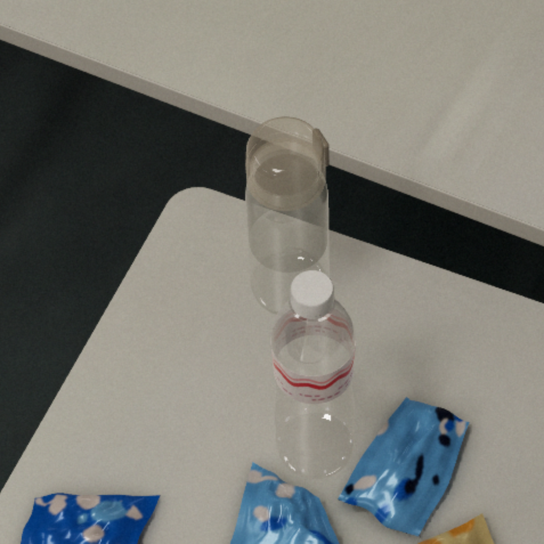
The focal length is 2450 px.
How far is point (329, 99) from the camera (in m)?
2.087
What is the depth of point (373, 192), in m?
2.943
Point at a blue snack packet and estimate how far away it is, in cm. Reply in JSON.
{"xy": [387, 485], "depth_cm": 186.4}
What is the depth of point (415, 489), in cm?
186.9
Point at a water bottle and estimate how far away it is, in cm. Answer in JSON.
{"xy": [302, 431], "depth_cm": 182.6}
